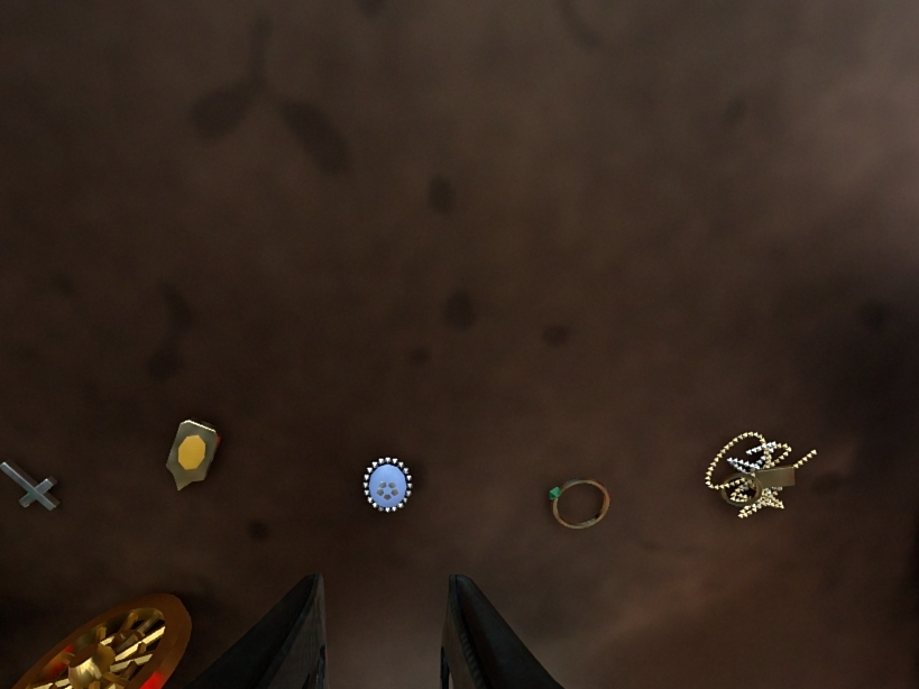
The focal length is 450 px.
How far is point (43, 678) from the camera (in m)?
0.14
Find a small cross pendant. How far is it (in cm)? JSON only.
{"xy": [11, 469], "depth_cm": 14.0}
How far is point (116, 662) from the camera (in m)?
0.13
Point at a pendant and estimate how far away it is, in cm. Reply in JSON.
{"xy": [198, 458], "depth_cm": 13.9}
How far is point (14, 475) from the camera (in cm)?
14.1
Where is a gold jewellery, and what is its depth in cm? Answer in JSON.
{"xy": [782, 472], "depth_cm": 13.8}
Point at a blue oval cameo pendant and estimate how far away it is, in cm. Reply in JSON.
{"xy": [380, 485], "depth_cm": 14.1}
